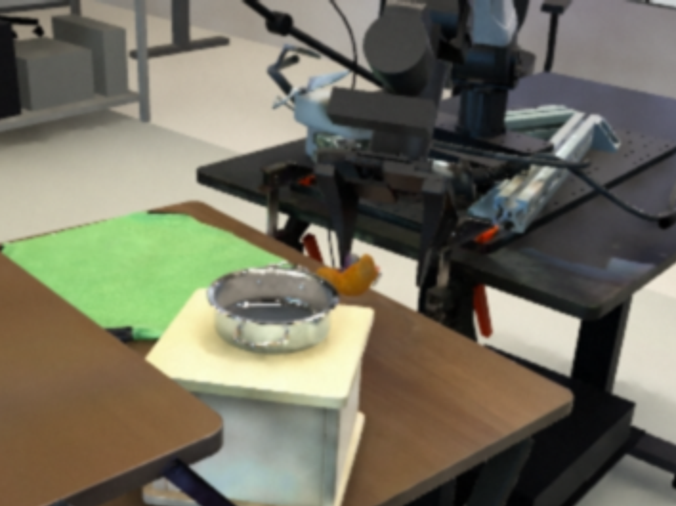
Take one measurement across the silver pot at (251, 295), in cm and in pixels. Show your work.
Real size: about 9.5 cm
Opposite edges: (214, 320), (339, 298)
Size in pixels = sqrt((339 - 214)^2 + (320 - 298)^2) = 127 px
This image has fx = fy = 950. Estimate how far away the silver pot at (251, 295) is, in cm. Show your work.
Depth = focal length * real size / size in pixels = 950 * 9.5 / 127 = 71.1 cm
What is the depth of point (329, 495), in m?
0.692
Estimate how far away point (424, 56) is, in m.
0.822
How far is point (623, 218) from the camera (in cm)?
123.3
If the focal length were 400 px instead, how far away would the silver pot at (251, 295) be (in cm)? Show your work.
Depth = focal length * real size / size in pixels = 400 * 9.5 / 127 = 29.9 cm
